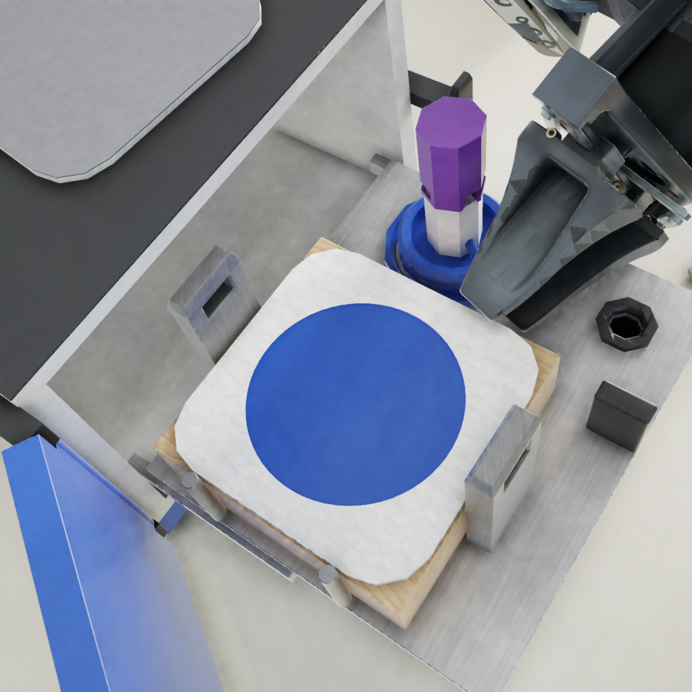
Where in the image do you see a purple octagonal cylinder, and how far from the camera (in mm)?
(460, 134), 334 mm

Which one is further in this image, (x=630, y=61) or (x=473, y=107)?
(x=473, y=107)

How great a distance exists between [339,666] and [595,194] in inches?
9.50

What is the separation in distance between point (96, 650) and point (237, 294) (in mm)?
162

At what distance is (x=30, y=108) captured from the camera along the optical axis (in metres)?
0.341

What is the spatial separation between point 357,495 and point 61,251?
0.145 meters

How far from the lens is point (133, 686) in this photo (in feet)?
0.830

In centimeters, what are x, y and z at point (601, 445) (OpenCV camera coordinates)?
(11.1, 4.3, 36.0)

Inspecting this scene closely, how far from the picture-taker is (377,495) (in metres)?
0.324

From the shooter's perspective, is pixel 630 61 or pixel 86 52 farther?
pixel 86 52

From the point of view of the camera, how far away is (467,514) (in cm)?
31.7

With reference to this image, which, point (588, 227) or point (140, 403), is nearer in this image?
point (588, 227)

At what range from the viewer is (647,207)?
390mm

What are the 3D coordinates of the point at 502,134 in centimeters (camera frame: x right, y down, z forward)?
(9.9, -13.4, 52.7)

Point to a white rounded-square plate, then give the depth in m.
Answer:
(372, 380), 0.348 m

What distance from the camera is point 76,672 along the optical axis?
0.236 metres

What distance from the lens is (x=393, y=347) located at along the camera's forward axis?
1.163ft

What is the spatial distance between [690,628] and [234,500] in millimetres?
215

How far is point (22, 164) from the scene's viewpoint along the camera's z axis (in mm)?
330
